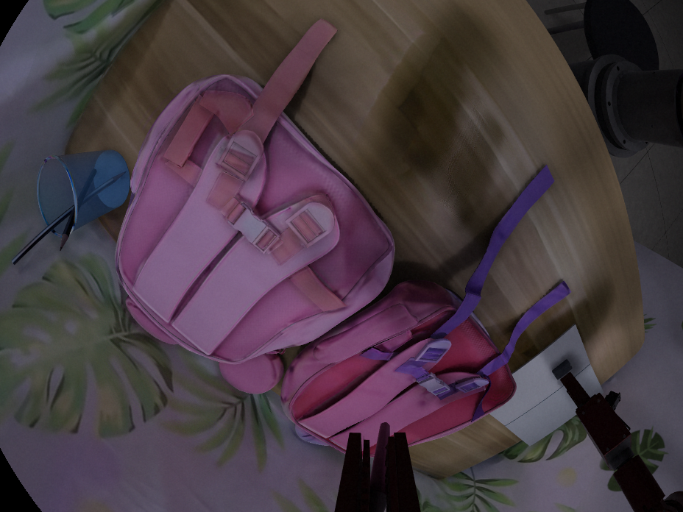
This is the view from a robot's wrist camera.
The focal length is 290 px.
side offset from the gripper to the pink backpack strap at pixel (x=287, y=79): Left 8 cm.
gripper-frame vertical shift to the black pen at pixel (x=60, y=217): Up 8 cm.
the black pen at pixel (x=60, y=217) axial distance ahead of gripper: 12 cm.
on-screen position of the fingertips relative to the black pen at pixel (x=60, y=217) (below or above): Below.
